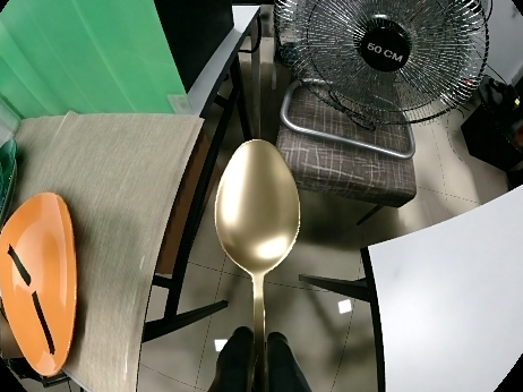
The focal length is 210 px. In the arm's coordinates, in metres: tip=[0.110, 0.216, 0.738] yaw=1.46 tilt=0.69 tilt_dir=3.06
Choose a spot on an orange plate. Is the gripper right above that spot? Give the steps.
Orange plate: at (35, 267)
Spot straight below the gripper: (265, 282)
Error right in the image ≈ -0.290 m
Error up in the image ≈ -0.004 m
Image right, in the arm's axes = (cos(yaw), sin(yaw)) = (cos(1.46), sin(1.46)) = (0.111, 0.994)
Image up, in the arm's axes = (-sin(yaw), cos(yaw)) = (-0.994, 0.111)
Move = error right × image right + error up × image up = -0.290 × (0.111, 0.994) + (-0.004) × (-0.994, 0.111) = (-0.028, -0.289) m
Goal = tip + move = (0.110, 0.216) + (-0.028, -0.289) = (0.082, -0.073) m
Length of the move = √((-0.028)² + (-0.289)²) = 0.290 m
Lined up (within 0.02 m)? 0.290 ≥ 0.02, so no
